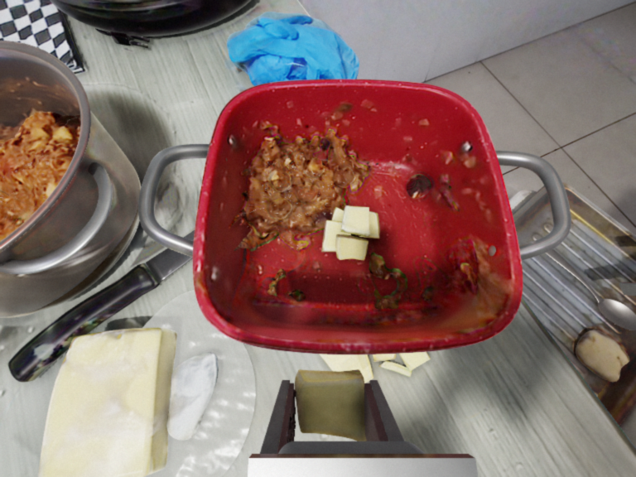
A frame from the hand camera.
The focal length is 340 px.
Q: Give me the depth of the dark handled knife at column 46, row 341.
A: Approx. 0.304 meters.
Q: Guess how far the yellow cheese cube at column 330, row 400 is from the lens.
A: Approx. 0.145 meters.
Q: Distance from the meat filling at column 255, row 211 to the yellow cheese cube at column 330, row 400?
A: Approx. 0.234 meters.
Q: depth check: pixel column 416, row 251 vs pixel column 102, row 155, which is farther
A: Pixel column 416, row 251.
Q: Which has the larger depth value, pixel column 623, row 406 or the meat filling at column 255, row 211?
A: Pixel column 623, row 406.
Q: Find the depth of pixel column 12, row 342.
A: Approx. 0.321 meters.
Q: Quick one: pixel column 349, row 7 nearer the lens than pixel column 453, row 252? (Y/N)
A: N.
